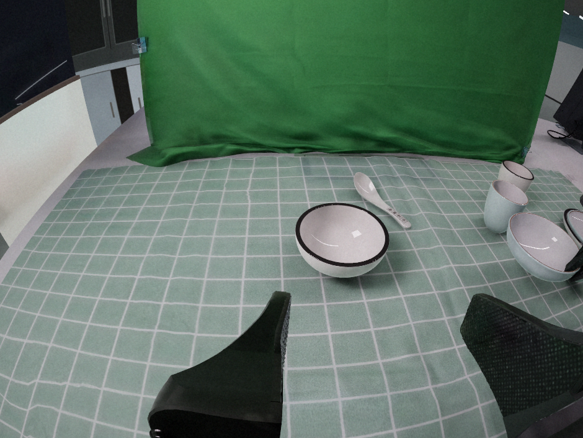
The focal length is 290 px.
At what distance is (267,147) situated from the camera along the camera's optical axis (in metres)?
0.602

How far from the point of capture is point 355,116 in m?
0.562

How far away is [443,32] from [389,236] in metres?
0.444

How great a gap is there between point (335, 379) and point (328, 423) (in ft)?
0.144

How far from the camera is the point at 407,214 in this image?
44.7cm

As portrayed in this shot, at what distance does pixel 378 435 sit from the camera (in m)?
0.202

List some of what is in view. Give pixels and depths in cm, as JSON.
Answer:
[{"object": "white bowl", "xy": [325, 248], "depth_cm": 37.4}, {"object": "white spoon", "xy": [361, 183], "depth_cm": 49.0}]

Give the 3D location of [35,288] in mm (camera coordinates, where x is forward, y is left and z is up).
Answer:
(299, 371, -102)

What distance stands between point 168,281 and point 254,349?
1.010 ft

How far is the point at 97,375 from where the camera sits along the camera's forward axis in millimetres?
227

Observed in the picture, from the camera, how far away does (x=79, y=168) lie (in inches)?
22.63

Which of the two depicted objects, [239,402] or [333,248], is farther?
[333,248]

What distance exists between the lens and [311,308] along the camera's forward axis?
0.314 metres

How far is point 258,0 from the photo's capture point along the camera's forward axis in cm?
41.9

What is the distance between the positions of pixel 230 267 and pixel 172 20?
0.460m

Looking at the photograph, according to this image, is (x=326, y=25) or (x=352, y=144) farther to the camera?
(x=352, y=144)

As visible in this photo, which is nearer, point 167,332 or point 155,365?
point 155,365

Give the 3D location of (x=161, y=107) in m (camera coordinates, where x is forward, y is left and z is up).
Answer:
(0.543, 0.273, 0.235)
